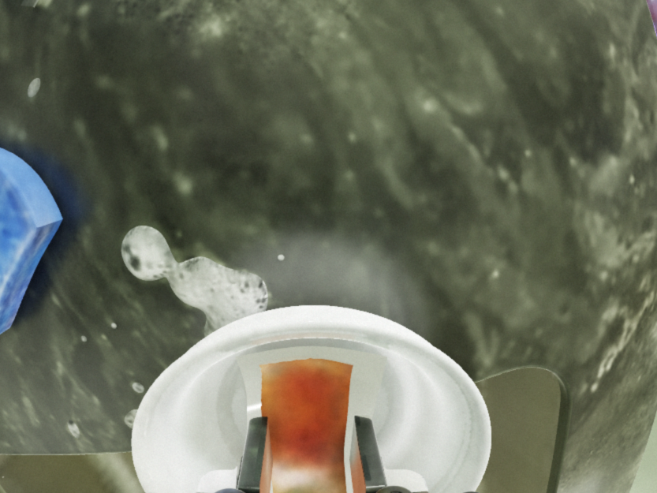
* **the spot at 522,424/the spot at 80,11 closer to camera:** the spot at 80,11
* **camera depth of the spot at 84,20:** 11.5 cm
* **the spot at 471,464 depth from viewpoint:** 11.1 cm
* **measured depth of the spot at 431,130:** 13.4 cm
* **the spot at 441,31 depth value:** 12.6 cm
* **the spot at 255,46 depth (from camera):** 12.4 cm
